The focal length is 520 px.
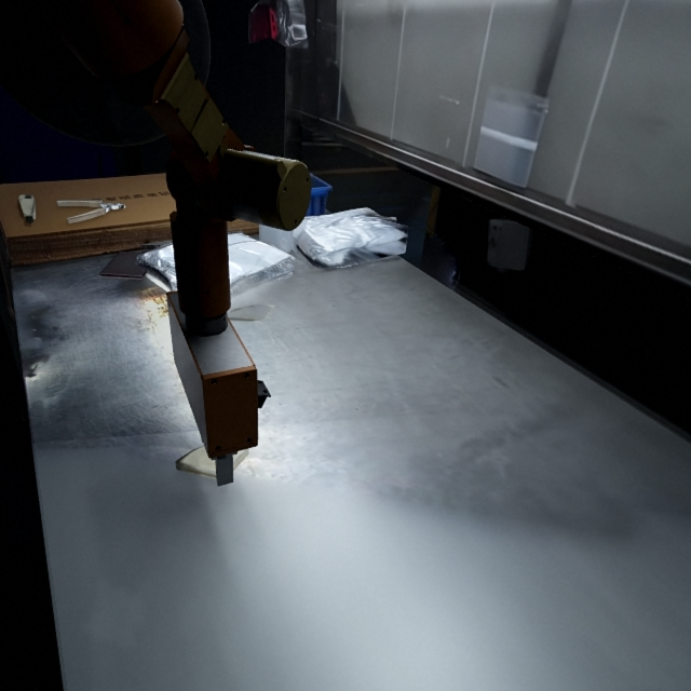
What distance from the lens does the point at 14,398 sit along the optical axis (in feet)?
3.524

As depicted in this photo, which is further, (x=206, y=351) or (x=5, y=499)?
(x=5, y=499)

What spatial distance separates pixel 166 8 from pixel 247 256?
0.707 m

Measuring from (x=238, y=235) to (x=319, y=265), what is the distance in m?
0.171

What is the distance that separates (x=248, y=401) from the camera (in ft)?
1.406

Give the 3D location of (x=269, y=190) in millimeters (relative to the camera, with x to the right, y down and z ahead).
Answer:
(-50, -103, 348)

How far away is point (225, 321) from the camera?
0.457m

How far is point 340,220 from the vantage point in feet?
3.524

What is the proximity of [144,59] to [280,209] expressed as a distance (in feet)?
0.397

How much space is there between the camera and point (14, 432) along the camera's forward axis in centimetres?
109.3

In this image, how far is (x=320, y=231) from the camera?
104.1 centimetres

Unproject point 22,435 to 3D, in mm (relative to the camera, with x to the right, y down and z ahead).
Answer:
(-687, 192, 1115)

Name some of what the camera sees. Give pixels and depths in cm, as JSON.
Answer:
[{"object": "side cutters", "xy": [69, 202], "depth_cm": 103.1}, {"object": "dark brown rectangular plate", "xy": [119, 263], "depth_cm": 95.0}]

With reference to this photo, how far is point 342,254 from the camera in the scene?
3.303 feet

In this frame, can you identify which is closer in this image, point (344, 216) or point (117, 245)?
point (117, 245)

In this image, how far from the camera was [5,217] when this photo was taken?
958 mm

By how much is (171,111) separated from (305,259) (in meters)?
0.742

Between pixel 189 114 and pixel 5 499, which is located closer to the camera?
pixel 189 114
